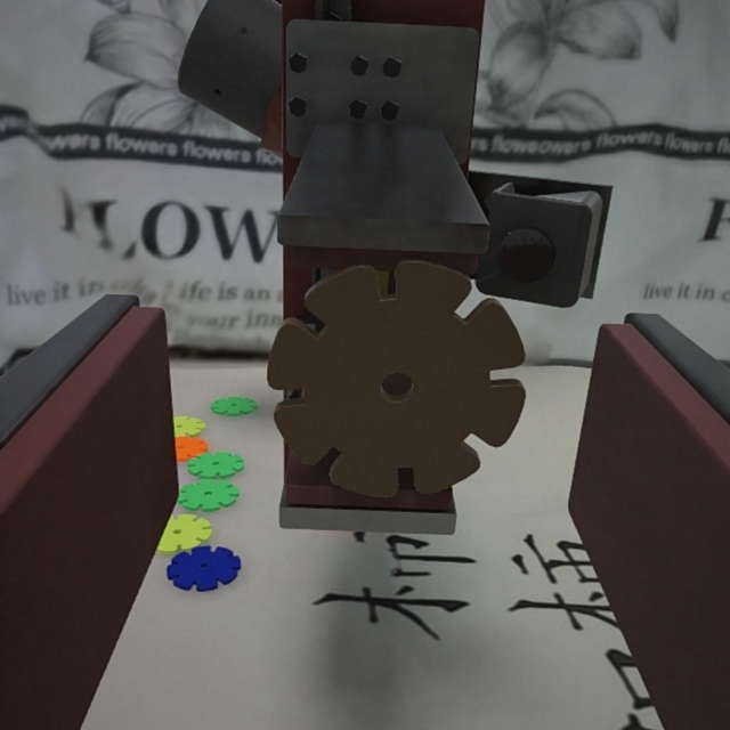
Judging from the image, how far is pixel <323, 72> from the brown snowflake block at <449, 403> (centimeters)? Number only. 8.3
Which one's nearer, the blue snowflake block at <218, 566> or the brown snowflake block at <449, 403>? brown snowflake block
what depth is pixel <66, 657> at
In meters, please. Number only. 0.051
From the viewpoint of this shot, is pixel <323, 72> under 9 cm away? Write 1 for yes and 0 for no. 0
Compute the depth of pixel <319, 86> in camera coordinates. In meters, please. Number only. 0.144
